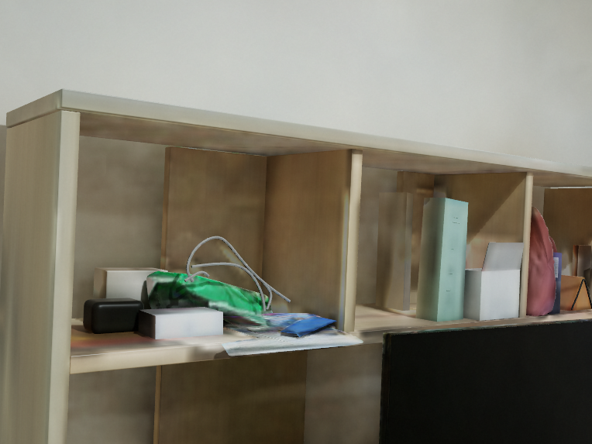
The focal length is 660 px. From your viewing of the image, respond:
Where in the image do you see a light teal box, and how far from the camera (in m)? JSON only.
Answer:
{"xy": [442, 266], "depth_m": 1.041}

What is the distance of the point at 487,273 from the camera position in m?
1.08

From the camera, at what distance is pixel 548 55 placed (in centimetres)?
155.6

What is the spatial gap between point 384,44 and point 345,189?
1.515 ft

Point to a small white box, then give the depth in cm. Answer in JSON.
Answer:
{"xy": [148, 323], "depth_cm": 80.3}

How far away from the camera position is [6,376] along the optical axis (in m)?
0.81

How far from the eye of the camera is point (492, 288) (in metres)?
1.09

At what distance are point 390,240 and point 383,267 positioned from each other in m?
0.05

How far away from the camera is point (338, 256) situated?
0.92 m

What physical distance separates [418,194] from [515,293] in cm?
26.8

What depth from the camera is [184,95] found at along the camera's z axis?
3.323 ft

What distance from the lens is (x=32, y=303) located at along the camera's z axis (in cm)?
72.5

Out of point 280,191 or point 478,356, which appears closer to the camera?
point 478,356

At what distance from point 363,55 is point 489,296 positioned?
490 mm

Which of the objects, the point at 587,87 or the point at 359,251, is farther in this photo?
the point at 587,87

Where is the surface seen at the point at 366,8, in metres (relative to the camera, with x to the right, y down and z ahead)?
(0.131, -0.394, 1.222)

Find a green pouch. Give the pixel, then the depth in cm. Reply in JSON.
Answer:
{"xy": [163, 296], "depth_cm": 86.7}

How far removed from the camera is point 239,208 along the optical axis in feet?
3.41

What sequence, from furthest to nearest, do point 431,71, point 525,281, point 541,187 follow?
point 541,187 > point 431,71 > point 525,281

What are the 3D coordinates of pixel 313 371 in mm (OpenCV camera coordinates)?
(31, 267, 1180)
